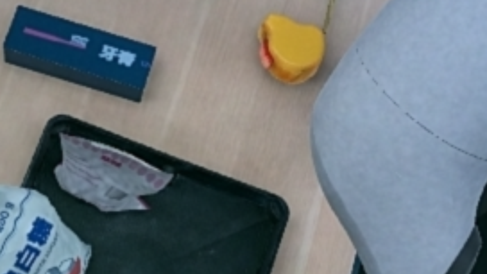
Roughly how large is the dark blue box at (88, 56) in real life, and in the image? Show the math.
Physical size ≈ 16.1 cm
Edge pixels: (7, 32), (148, 75)
Size in pixels = sqrt((148 - 7)^2 + (75 - 32)^2) = 147 px
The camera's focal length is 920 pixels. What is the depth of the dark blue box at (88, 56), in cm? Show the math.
Distance = focal length * physical size / size in pixels = 920 * 16.1 / 147 = 100.8 cm
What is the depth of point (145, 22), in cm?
107.9
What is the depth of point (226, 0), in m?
1.10
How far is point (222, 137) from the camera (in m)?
1.05
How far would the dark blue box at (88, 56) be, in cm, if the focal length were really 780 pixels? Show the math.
Distance = focal length * physical size / size in pixels = 780 * 16.1 / 147 = 85.4 cm
